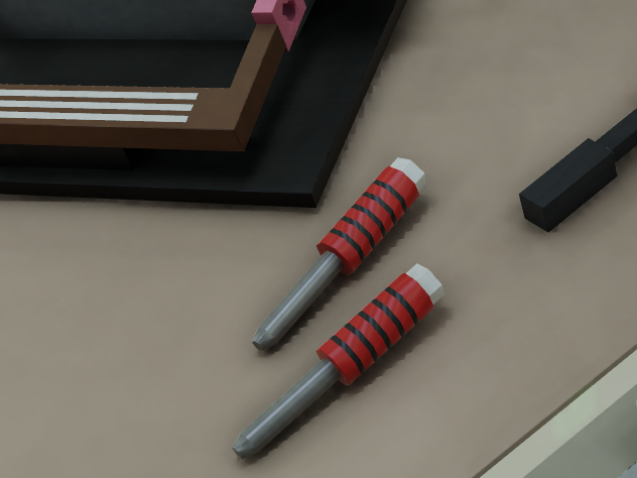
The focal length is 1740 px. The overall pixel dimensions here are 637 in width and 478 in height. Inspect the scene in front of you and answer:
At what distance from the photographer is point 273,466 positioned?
54.4 cm

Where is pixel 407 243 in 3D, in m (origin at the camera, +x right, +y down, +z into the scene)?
(0.031, 0.002, 0.599)

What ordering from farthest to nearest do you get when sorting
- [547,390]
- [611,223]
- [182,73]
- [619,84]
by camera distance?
[182,73]
[619,84]
[611,223]
[547,390]

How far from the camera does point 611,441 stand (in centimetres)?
164.8

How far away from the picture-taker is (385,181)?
1.957 ft

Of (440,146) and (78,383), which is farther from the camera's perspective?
(440,146)

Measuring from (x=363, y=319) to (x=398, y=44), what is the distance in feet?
0.530

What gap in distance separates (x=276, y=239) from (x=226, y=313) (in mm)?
36

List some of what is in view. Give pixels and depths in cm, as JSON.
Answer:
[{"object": "bolt", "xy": [406, 290], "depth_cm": 55.7}]

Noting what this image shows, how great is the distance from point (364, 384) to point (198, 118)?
0.408 feet

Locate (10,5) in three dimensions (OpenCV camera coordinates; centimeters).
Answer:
(-12.6, -9.6, 71.9)

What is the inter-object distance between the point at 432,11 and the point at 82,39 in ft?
0.480

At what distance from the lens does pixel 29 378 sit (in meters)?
0.600

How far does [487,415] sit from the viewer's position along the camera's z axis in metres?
0.536

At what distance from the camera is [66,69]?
0.708 meters

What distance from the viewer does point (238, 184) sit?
63.0cm

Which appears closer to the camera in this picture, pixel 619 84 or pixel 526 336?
pixel 526 336

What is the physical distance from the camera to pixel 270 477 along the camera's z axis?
541mm
